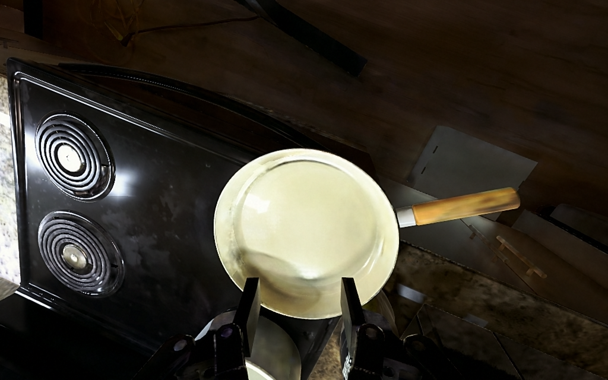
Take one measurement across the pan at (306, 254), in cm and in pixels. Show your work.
Real span: about 29.7 cm
Edge pixels: (213, 233), (398, 233)
Span in the image = 398 - 213 = 185 px
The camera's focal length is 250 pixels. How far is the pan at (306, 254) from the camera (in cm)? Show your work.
Distance = focal length * real span / span in the image = 250 * 29.7 / 185 = 40.1 cm
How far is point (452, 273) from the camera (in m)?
0.486
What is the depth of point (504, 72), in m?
1.067
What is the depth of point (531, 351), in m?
0.471
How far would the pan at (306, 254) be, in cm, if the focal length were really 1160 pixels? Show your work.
Distance = focal length * real span / span in the image = 1160 * 29.7 / 185 = 186.2 cm
